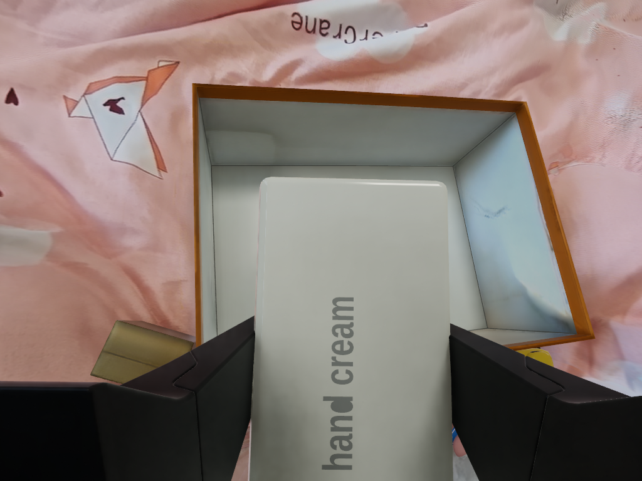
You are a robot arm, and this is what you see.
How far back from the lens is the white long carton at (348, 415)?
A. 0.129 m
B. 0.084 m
B.
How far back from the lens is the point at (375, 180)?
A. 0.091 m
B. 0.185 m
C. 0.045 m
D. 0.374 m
A.
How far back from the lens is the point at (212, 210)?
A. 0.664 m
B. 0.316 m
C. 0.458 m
B.
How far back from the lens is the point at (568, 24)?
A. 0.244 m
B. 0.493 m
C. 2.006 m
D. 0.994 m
B.
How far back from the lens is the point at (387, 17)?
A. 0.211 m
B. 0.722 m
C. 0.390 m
C.
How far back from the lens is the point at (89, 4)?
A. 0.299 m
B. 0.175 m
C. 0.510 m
A.
